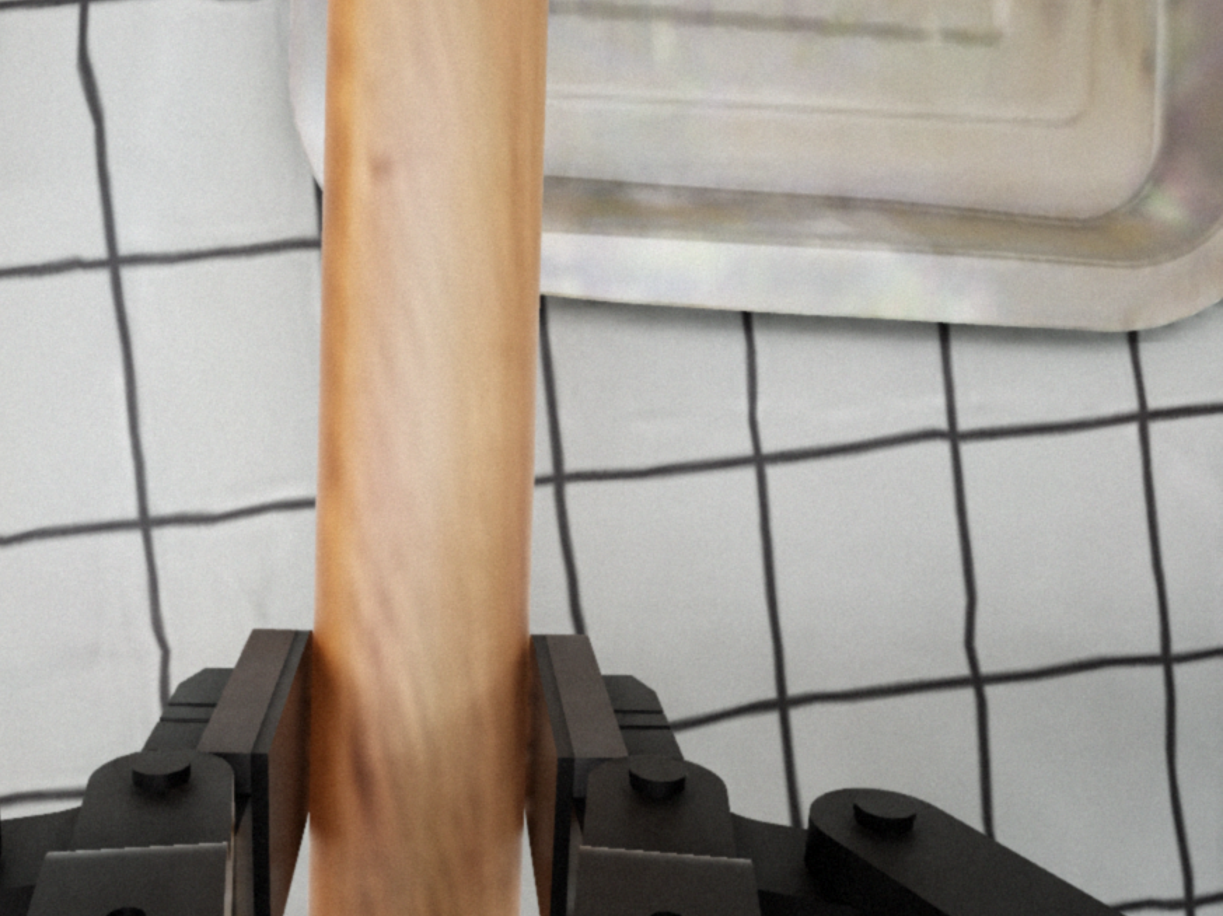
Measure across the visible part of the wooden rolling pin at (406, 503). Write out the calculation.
Real span ≈ 2.5 cm
Opposite edges: (316, 501), (533, 506)
Apparent span = √((533 - 316)² + (506 - 501)²) = 217 px
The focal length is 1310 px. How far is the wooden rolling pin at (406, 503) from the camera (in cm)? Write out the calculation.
Depth = focal length × real span / apparent span = 1310 × 2.5 / 217 = 15.1 cm
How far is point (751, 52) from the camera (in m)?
0.241
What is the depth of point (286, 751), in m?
0.132
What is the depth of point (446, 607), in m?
0.142
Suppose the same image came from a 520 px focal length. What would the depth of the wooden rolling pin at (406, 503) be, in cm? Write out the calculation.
Depth = focal length × real span / apparent span = 520 × 2.5 / 217 = 6.0 cm
